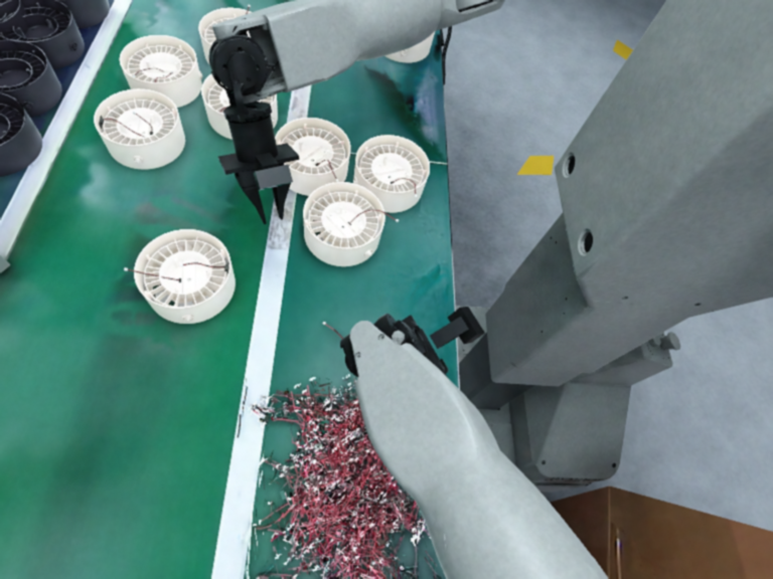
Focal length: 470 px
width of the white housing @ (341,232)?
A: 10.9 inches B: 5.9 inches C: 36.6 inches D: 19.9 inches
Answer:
B
